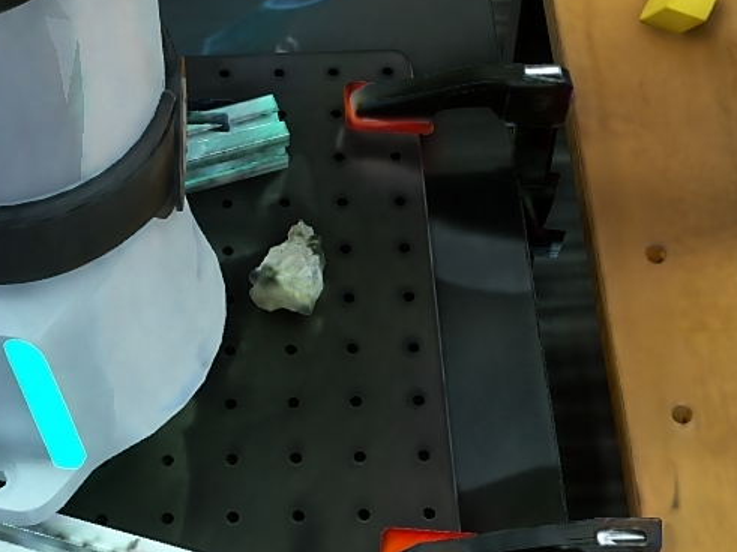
What depth would a depth sensor at the camera report for the small yellow block at pixel (694,3)? Answer in a sentence. Looking through the camera, the small yellow block at pixel (694,3) is about 33.7 inches away.
How much distance separates the camera from point (260,339)? Answer in a sentence. Looking through the camera, point (260,339) is about 29.4 inches away.
What is the depth value of point (68,492)? Answer in a sentence. Point (68,492) sits 25.7 inches from the camera.
What's the depth to point (476,324)? Answer in a sentence. Seen from the camera, point (476,324) lies at a depth of 30.4 inches.
Figure out whether point (415,380) or point (102,180) is nearer the camera. Answer in a sentence. Checking point (102,180) against point (415,380), the one with less depth is point (102,180).
What is the distance between the camera and point (427,248)? Answer in a sentence. The z-distance from the camera to point (427,248) is 30.6 inches.
